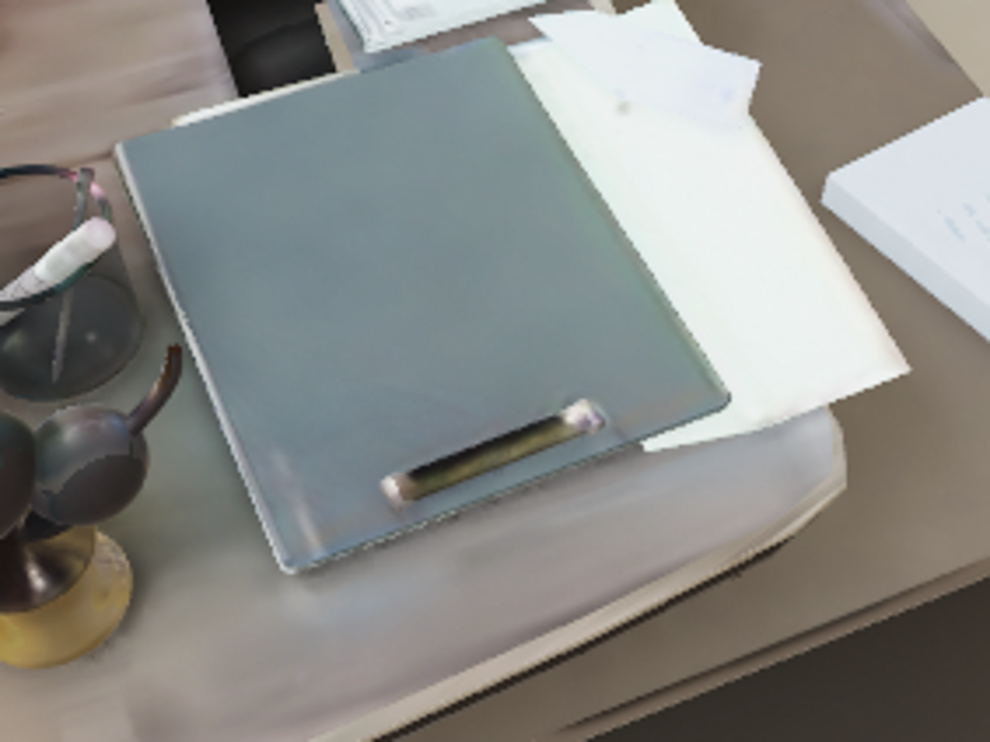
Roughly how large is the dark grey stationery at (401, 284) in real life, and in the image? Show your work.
True size ≈ 23.8 cm
Endpoints: (199, 369), (605, 199)
Size in pixels = √((605 - 199)² + (369 - 199)²) = 440 px
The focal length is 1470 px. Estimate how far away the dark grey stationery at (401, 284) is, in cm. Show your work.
Distance = focal length × true size / size in pixels = 1470 × 23.8 / 440 = 79.5 cm
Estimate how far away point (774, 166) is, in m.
0.870
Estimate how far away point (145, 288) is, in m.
0.798
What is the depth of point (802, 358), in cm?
78.2
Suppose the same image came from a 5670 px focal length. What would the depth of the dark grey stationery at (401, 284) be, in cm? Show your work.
Distance = focal length × true size / size in pixels = 5670 × 23.8 / 440 = 306.7 cm
